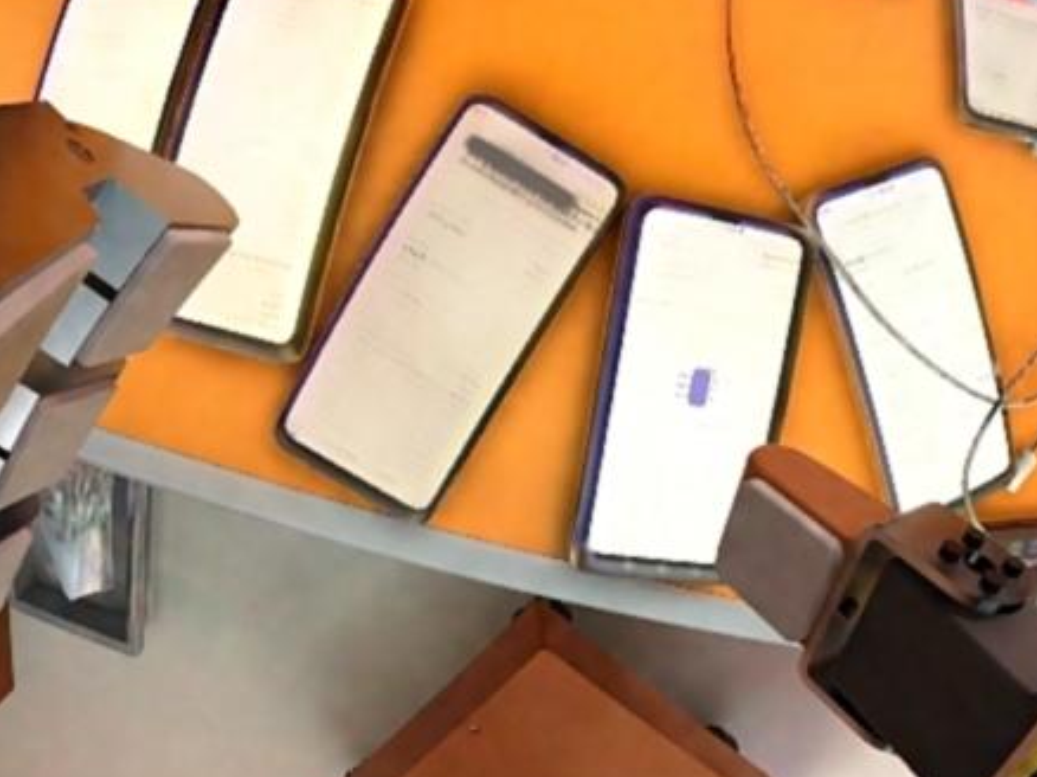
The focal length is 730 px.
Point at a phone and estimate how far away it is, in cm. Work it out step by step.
Pixel: (422, 280)
Edge pixels: (338, 483), (553, 132)
Apparent size = sqrt((553 - 338)^2 + (483 - 132)^2) = 412 px
Real size: about 17.3 cm
Distance = focal length * real size / apparent size = 730 * 17.3 / 412 = 30.7 cm
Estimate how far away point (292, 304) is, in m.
0.280
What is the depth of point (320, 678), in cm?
122.6
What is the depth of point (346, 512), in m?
0.312
